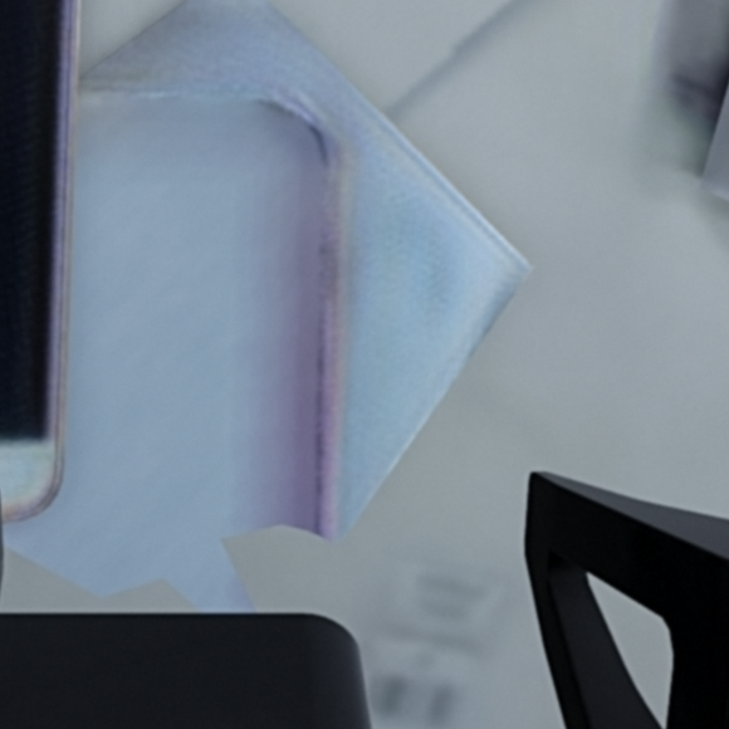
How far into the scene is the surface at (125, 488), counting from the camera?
318 mm
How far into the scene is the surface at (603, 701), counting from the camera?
190 mm
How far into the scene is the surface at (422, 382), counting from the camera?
342 mm
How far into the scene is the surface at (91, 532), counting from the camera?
317 mm
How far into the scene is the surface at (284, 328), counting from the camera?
325 mm
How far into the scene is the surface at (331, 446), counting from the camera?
336 mm
